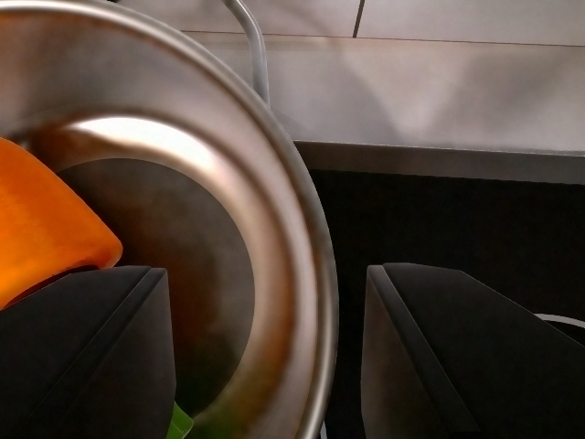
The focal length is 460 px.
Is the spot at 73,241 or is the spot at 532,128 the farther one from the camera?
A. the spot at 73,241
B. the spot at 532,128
B. the spot at 532,128
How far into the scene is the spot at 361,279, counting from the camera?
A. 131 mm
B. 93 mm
A. 131 mm
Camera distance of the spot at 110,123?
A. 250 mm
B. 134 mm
B. 134 mm
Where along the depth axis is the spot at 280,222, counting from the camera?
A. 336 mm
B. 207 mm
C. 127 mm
C. 127 mm
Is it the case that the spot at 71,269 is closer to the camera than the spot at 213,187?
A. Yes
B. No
A. Yes
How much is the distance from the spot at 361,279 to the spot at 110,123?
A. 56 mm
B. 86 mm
B. 86 mm
